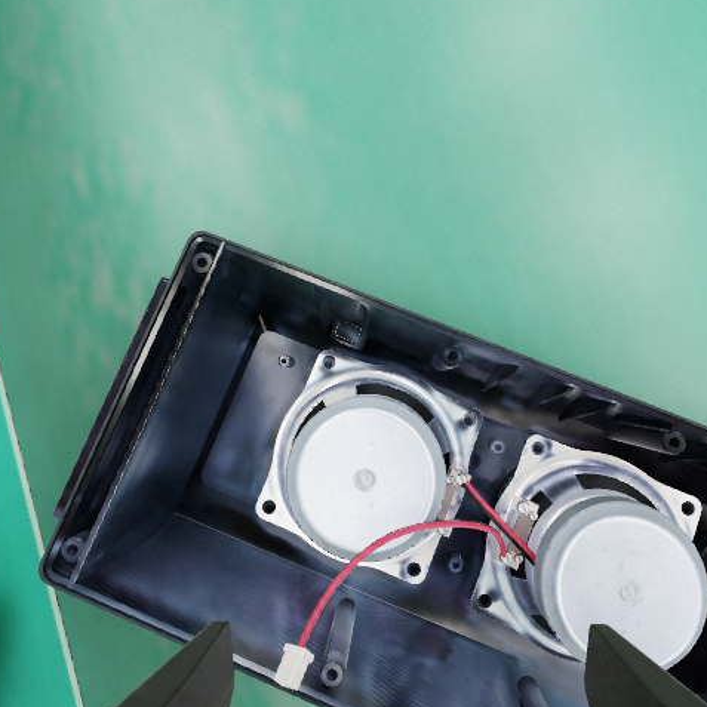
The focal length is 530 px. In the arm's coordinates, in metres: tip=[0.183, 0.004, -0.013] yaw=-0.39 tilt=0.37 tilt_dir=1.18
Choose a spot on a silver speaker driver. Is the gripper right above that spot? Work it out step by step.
Silver speaker driver: at (371, 457)
Where the gripper would land: (403, 552)
Gap right in the picture ~ -0.009 m
Gap up in the picture ~ 0.027 m
Picture right, in the arm's axes = (cos(yaw), sin(yaw)) = (cos(-0.39), sin(-0.39)) = (0.925, -0.380)
Picture up, in the arm's axes = (-sin(yaw), cos(yaw)) = (0.380, 0.925)
Move = gap right * picture right + gap up * picture up = -0.009 * (0.925, -0.380) + 0.027 * (0.380, 0.925) = (0.002, 0.028) m
Target = tip + move = (0.183, 0.004) + (0.002, 0.028) = (0.185, 0.032) m
Length of the move = sqrt(0.002**2 + 0.028**2) = 0.028 m
Lined up (within 0.02 m)? 0.028 >= 0.02, so no
